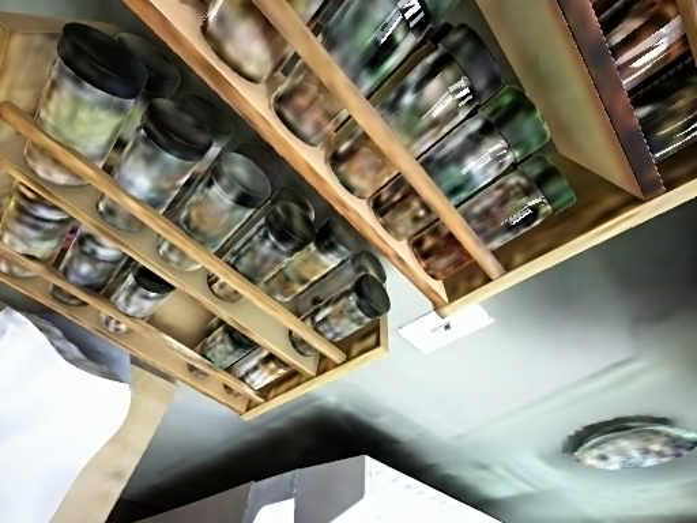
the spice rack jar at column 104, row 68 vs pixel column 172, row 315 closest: The spice rack jar at column 104, row 68.
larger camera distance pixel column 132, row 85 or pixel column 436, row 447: Pixel column 436, row 447.
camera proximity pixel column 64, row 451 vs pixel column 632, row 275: Pixel column 64, row 451.
